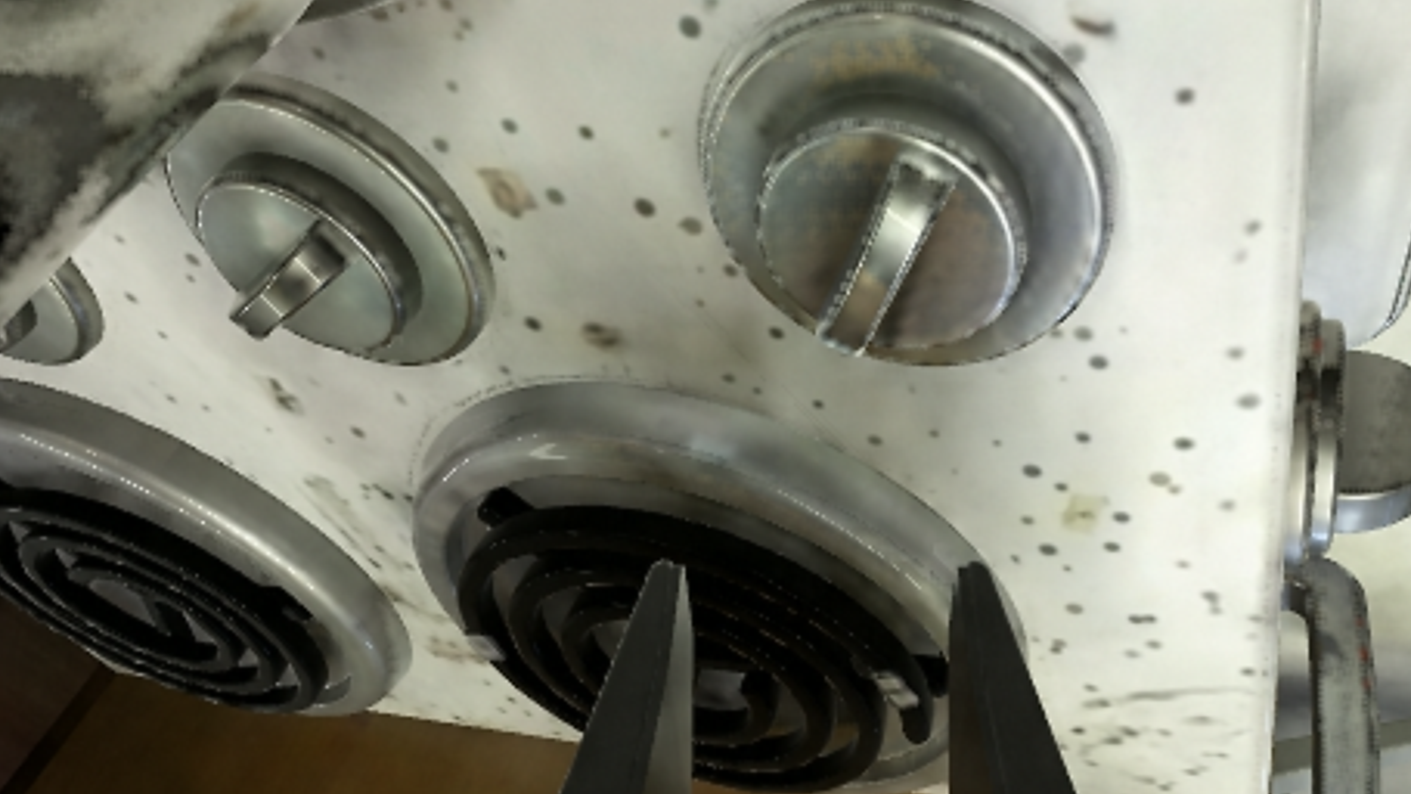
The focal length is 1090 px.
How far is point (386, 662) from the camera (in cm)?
29.1
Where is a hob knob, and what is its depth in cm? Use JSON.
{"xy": [913, 237], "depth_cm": 12.1}
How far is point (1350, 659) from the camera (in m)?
0.324
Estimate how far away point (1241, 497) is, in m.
0.166
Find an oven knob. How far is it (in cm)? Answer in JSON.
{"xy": [1362, 435], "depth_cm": 21.3}
